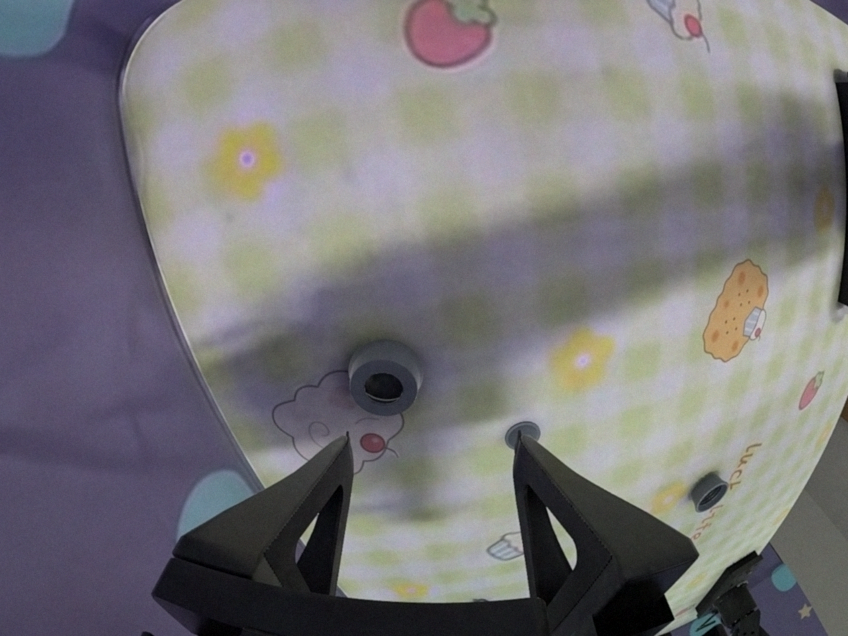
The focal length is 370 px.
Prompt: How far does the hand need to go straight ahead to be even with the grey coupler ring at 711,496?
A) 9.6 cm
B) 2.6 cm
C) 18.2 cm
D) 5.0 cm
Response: D)

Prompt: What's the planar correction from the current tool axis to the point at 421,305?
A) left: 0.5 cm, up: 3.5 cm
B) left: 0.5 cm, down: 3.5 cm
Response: A)

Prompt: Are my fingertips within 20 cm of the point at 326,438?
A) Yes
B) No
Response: A)

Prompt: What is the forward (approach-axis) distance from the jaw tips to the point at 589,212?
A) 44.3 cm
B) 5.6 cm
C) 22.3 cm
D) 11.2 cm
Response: B)

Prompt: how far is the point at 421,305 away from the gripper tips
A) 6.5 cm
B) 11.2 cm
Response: A)

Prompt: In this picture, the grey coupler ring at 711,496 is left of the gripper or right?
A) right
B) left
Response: A)

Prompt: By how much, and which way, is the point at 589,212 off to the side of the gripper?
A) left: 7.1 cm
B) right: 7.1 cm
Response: B)

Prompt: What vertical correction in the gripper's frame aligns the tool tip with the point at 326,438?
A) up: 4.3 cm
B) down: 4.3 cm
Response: B)

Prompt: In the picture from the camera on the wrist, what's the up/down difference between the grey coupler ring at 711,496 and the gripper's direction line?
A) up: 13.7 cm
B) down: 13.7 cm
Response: B)

